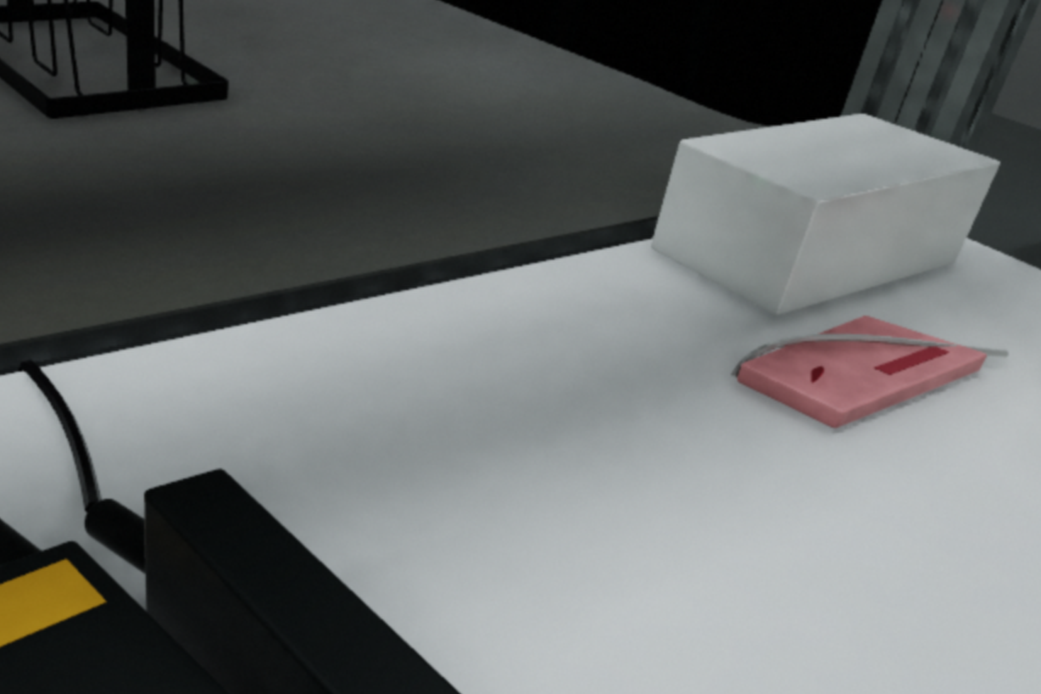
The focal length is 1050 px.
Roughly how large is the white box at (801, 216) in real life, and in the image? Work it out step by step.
Real size: about 19.8 cm
Edge pixels: (652, 238), (988, 189)
Apparent size = sqrt((988 - 652)^2 + (238 - 189)^2) = 340 px
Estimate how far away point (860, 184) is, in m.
0.543
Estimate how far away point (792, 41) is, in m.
0.837
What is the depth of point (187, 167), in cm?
61.6
